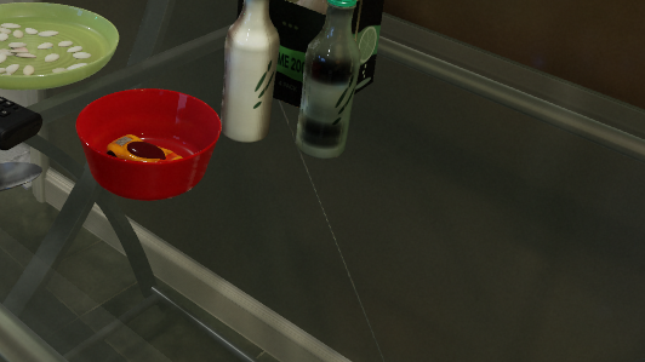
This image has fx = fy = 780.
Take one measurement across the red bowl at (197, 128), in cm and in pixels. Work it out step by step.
Physical size ≈ 10.5 cm
Edge pixels: (81, 144), (215, 144)
Size in pixels = 215 - 81 = 134 px
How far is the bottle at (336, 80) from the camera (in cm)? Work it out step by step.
Physical size ≈ 4.8 cm
Edge pixels: (303, 75), (356, 84)
Size in pixels = √((356 - 303)² + (84 - 75)²) = 54 px
Depth = focal length · physical size / size in pixels = 780 · 4.8 / 54 = 69.3 cm
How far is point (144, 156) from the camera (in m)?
0.649
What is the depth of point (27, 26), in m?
0.886
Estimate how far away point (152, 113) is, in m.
0.701
